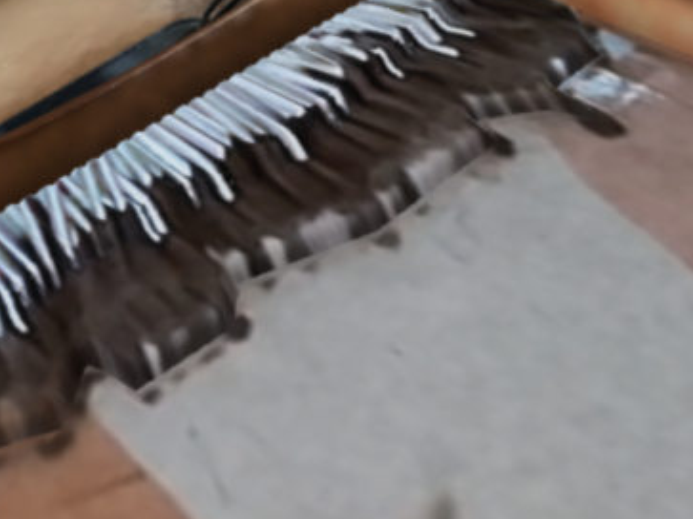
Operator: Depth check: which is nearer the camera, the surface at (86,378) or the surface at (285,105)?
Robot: The surface at (86,378)
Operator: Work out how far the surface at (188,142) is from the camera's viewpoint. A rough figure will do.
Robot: 38 cm
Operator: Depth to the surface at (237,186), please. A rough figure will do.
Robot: 37 cm
